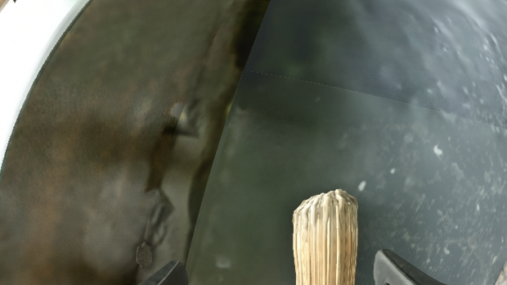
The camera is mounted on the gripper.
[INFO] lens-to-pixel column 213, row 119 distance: 365 millimetres
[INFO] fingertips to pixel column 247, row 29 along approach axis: 414 millimetres
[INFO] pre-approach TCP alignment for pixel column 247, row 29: 51 millimetres left, then 140 millimetres up
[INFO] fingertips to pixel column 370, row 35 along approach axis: 165 millimetres
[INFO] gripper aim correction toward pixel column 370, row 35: 100 millimetres right, then 110 millimetres up
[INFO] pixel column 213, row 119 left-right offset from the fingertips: 96 millimetres left
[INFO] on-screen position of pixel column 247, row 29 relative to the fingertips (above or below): above
